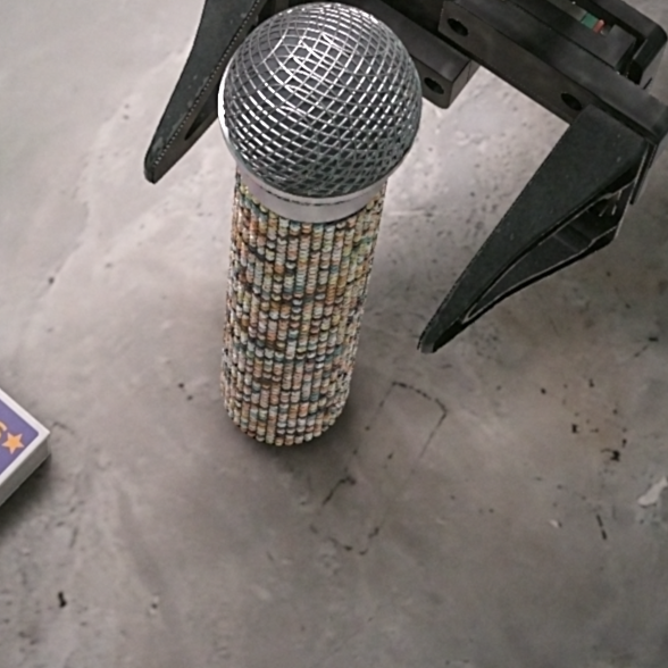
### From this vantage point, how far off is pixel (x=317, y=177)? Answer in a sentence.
The range from the camera to pixel (x=317, y=177) is 78.1 centimeters.

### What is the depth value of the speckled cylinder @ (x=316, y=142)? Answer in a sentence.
In this image, the depth of the speckled cylinder @ (x=316, y=142) is roughly 77.4 centimeters.

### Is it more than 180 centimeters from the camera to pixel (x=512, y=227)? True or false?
False

